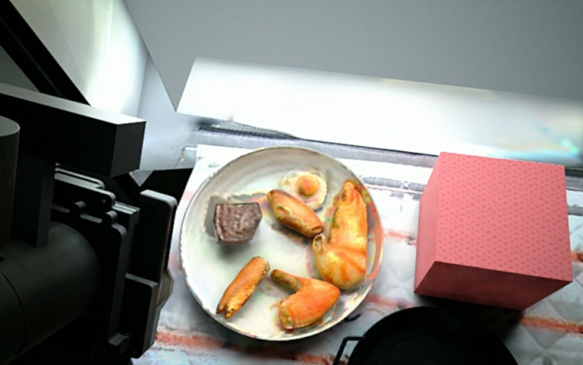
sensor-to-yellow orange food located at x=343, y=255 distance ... 0.45 m.
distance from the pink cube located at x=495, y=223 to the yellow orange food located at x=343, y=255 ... 0.14 m.
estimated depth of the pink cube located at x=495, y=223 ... 0.38 m.
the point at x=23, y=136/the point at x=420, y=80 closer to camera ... The point at x=23, y=136.
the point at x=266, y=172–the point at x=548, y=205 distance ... 0.26 m.
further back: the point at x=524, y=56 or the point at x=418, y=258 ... The point at x=524, y=56.
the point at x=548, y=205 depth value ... 0.38 m.
